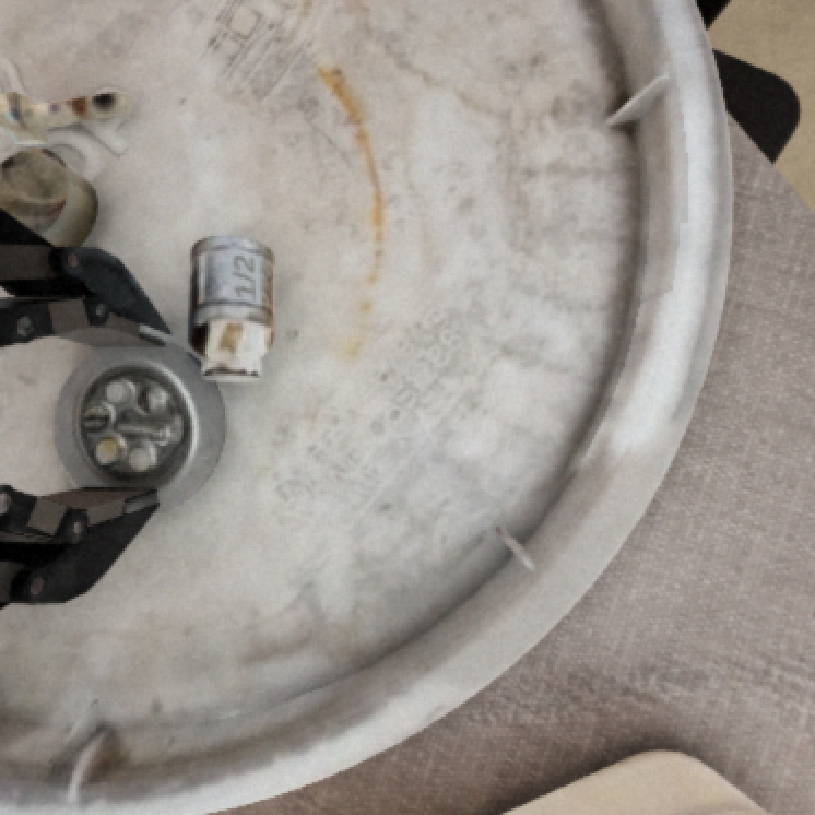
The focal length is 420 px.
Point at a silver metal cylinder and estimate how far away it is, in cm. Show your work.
Pixel: (217, 333)
Endpoints: (231, 235), (231, 382)
Apparent span = 382 - 235 = 147 px
True span ~ 4.9 cm
Distance = focal length * true span / apparent span = 420 * 4.9 / 147 = 14.0 cm
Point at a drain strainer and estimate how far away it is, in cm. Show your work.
Pixel: (130, 394)
Endpoints: (59, 393), (222, 449)
Apparent span = sqrt((222 - 59)**2 + (449 - 393)**2) = 172 px
True span ~ 6.5 cm
Distance = focal length * true span / apparent span = 420 * 6.5 / 172 = 15.9 cm
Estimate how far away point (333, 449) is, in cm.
15.5
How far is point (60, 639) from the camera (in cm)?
15.3
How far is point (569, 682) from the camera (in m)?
0.142
